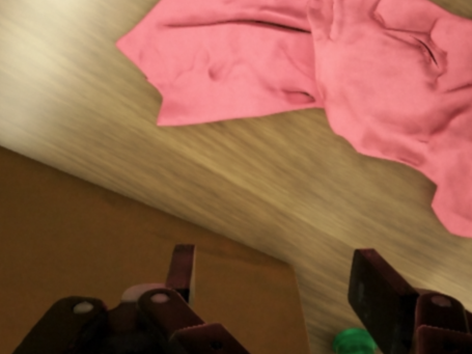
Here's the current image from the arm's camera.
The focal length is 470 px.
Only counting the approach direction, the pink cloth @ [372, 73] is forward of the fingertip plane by 23.3 centimetres.
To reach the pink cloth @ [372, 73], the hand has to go right.
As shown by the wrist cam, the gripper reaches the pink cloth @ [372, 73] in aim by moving up.
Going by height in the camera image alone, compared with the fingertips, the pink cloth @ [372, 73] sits higher.
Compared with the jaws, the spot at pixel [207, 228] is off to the left.
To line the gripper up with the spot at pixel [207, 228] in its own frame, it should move 1.2 centimetres left and 10.4 centimetres down.
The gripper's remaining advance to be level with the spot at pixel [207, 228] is 31.0 centimetres.
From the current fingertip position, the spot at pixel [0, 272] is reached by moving 16.1 centimetres left, 7.0 centimetres down and 14.3 centimetres forward.
